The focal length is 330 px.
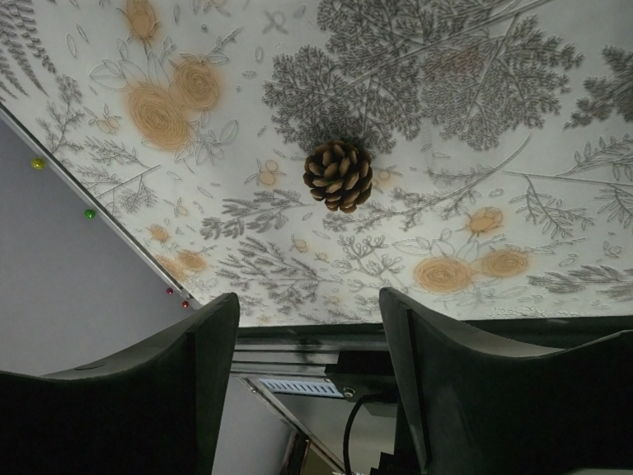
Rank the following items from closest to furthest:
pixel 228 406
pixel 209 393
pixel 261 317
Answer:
pixel 209 393
pixel 261 317
pixel 228 406

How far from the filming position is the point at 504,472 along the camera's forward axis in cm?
6.2

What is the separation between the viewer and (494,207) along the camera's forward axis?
0.632 feet

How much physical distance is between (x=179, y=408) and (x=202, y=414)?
0.046ft

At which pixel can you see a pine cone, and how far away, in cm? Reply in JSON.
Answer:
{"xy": [346, 165], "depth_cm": 16.6}

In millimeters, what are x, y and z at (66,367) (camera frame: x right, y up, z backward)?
(-247, -128, -325)

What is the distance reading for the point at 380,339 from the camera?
332 millimetres

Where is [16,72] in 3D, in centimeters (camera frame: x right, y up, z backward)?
(-19.7, 10.8, -21.6)

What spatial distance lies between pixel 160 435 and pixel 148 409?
0.011 metres

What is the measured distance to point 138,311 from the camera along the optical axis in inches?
15.70

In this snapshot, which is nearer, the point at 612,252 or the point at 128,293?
the point at 612,252

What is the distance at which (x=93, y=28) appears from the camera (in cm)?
18.2

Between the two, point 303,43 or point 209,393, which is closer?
point 209,393

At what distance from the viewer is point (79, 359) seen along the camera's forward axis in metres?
0.336

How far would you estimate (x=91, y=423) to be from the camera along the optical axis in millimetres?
55

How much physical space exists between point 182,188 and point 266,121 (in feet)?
0.316

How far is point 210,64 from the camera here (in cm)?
17.9
